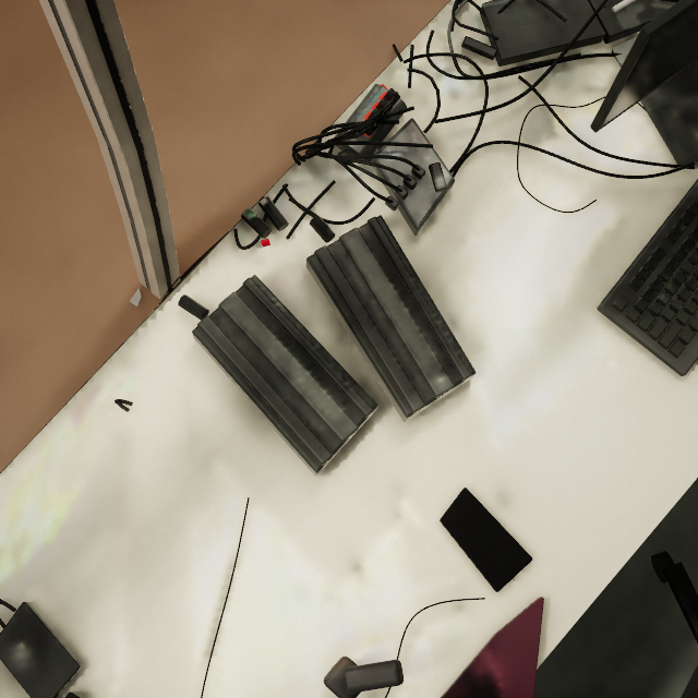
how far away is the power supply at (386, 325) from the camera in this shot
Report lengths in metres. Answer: 1.68 m
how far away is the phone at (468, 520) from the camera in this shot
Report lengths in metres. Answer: 1.67 m
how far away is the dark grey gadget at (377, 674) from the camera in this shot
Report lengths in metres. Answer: 1.51 m
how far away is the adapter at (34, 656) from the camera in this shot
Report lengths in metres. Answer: 1.59 m
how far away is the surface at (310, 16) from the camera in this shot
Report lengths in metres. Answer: 1.80 m
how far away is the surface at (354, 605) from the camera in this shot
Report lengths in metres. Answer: 1.65 m
